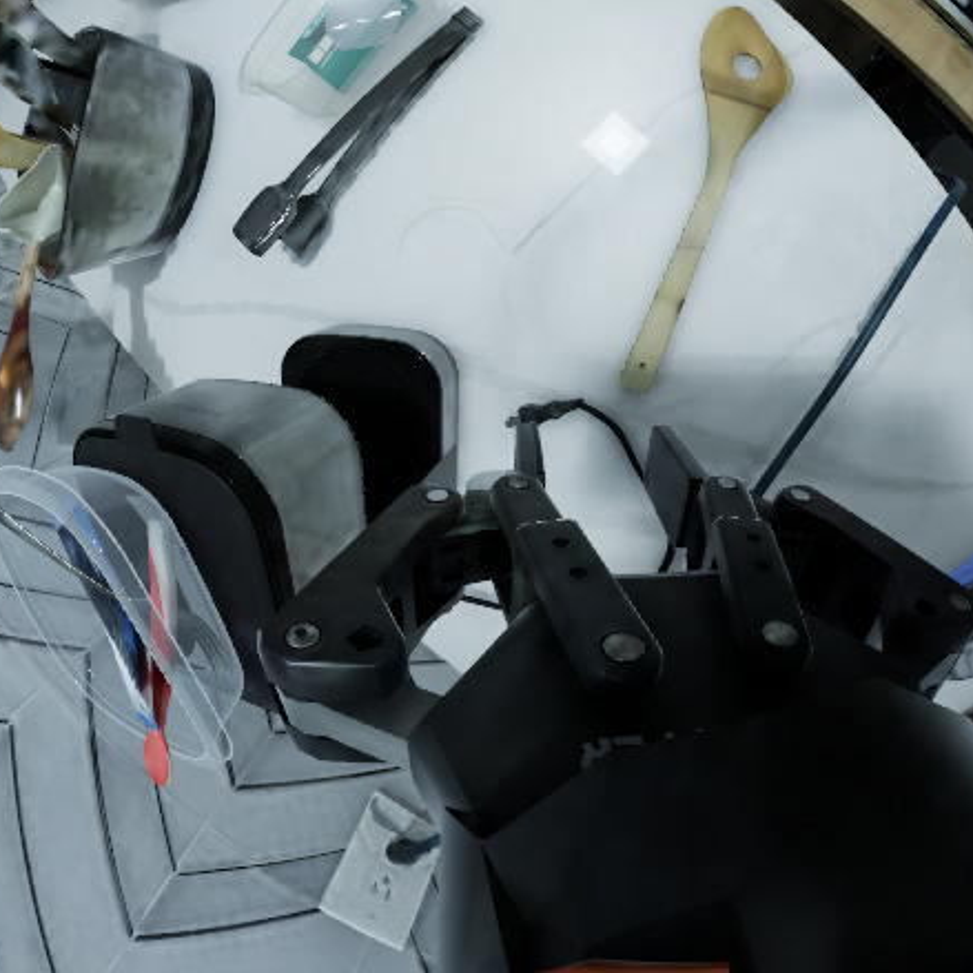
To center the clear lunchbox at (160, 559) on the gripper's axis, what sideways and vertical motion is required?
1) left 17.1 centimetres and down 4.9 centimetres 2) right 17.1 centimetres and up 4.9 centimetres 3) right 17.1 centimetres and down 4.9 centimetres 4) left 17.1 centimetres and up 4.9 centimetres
1) left 17.1 centimetres and down 4.9 centimetres
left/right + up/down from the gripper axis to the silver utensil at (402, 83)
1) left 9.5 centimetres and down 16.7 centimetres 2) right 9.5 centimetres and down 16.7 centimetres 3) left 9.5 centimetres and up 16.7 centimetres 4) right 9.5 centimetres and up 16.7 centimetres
3) left 9.5 centimetres and up 16.7 centimetres
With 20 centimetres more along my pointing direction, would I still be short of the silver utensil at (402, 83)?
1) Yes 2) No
1) Yes
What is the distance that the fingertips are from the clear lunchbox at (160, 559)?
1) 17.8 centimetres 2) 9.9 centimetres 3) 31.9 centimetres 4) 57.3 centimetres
1) 17.8 centimetres
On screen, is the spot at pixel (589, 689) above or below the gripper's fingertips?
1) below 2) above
1) below
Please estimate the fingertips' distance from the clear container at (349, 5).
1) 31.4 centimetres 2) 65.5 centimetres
1) 31.4 centimetres
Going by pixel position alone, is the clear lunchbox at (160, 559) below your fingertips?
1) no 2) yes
2) yes
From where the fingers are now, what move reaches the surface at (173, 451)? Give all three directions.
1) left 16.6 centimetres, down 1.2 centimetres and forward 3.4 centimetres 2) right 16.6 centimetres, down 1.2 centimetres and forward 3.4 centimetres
1) left 16.6 centimetres, down 1.2 centimetres and forward 3.4 centimetres
